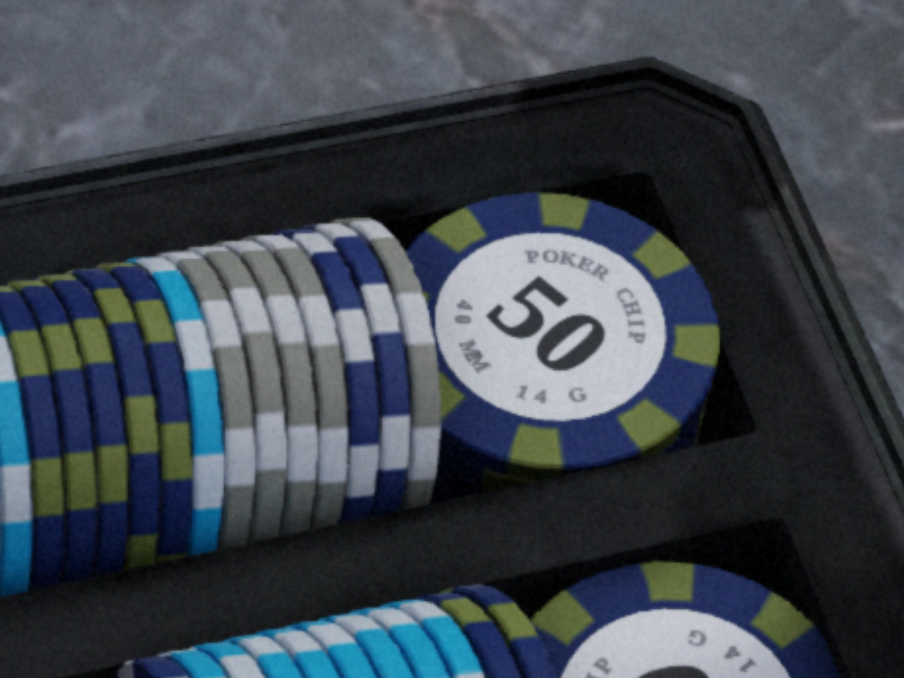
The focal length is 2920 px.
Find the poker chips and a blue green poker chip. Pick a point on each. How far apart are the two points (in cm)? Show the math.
Poker chips: at (563, 357), depth ≈ 33.5 cm
Blue green poker chip: at (106, 300), depth ≈ 31.8 cm
Difference across the image ≈ 5.1 cm
Depth difference = 33.5 − 31.8 = 1.7 cm
Distance = √(difference across the image² + depth difference²) = √(5.1² + 1.7²) = 5.4 cm
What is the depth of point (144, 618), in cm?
31.2
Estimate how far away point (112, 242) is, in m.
0.340
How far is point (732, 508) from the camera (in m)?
0.326
